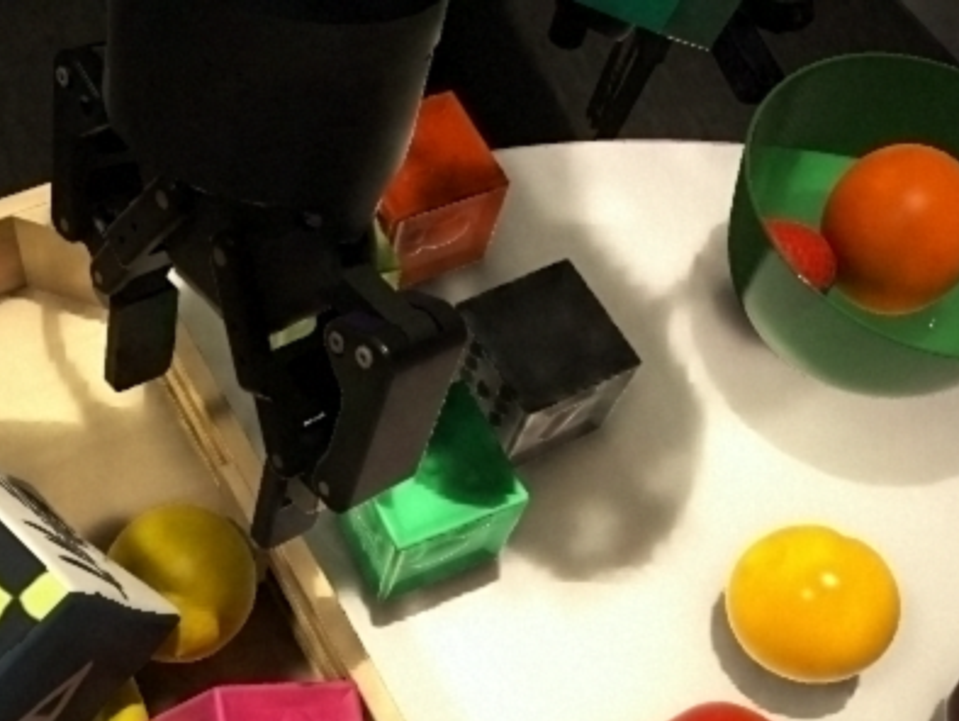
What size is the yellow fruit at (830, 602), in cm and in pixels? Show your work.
Physical span ≈ 6.1 cm
Endpoints: (725, 602), (899, 602)
Apparent span = 899 − 725 = 174 px
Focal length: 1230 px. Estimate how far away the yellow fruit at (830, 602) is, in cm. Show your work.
Depth = focal length × physical span ÷ apparent span = 1230 × 6.1 ÷ 174 = 43.1 cm
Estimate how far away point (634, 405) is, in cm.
52.8
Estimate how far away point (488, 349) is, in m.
0.464
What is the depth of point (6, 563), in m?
0.330
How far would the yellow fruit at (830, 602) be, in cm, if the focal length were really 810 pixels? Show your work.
Depth = focal length × physical span ÷ apparent span = 810 × 6.1 ÷ 174 = 28.4 cm
